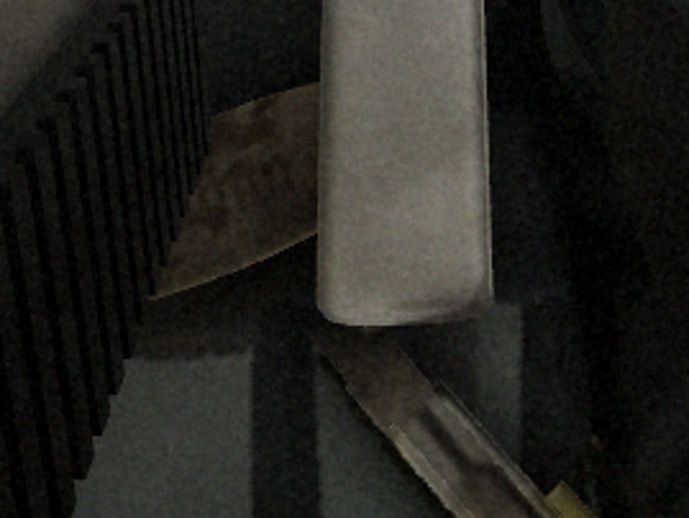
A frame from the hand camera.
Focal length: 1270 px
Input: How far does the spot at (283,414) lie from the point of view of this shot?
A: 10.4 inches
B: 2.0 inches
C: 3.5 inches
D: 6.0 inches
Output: D
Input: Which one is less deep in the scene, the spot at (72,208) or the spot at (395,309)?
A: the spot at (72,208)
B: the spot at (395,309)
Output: A
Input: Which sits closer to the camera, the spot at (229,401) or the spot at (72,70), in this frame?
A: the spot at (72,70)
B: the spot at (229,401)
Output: A
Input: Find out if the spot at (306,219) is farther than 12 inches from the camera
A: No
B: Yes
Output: A
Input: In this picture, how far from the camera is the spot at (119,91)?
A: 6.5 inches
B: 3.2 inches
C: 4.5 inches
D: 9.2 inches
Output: B
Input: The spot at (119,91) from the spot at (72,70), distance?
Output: 0.3 inches
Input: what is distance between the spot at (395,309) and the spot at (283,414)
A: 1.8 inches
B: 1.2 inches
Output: B
